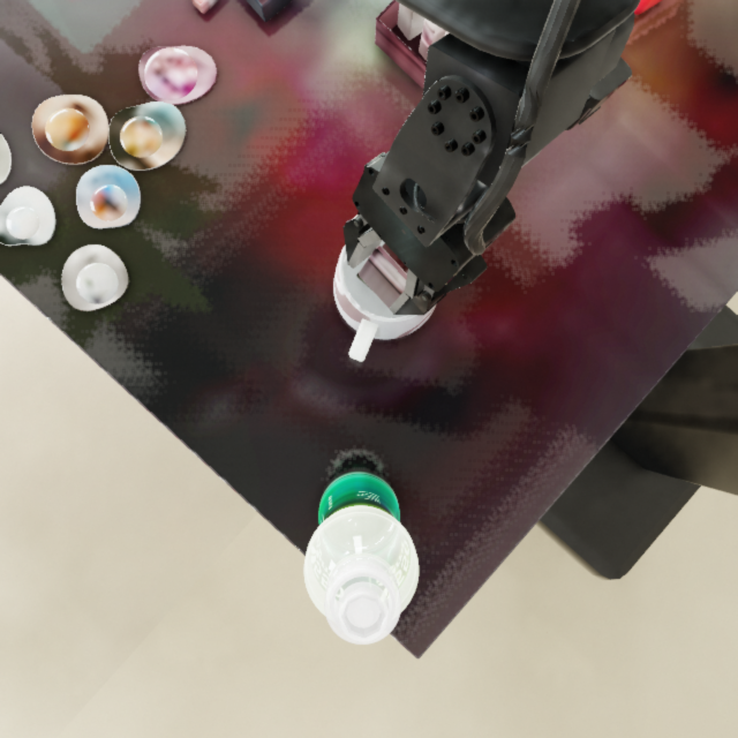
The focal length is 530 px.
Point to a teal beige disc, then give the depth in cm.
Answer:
[143,140], 49.7 cm

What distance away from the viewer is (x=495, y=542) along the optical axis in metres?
0.500

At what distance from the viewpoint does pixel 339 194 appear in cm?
50.6

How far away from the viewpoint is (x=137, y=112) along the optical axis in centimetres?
50.1

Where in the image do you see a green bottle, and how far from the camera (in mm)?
[363,528], 322 mm

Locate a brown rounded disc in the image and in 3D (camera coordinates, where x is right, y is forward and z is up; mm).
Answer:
(53,120), at (-294, 496, 231)

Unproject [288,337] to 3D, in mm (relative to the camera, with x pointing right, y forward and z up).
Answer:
(-75, 501, 30)

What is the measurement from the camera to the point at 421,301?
37.9cm

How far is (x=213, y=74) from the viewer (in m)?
0.504

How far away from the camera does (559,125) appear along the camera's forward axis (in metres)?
0.221

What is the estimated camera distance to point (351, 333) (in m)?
0.502

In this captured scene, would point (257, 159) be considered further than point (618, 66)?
Yes

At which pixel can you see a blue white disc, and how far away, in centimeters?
(105, 200), 49.4 centimeters

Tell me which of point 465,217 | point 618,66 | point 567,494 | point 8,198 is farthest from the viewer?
point 567,494

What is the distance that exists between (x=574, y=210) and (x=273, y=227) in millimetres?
288

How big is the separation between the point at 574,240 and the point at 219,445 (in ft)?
1.276

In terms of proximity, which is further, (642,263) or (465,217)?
(642,263)

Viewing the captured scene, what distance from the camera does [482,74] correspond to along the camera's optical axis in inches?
7.25

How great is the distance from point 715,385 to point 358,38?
60.2 cm

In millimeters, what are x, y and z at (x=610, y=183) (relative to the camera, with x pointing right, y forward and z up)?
(233, 514, 179)

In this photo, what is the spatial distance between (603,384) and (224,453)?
364 millimetres
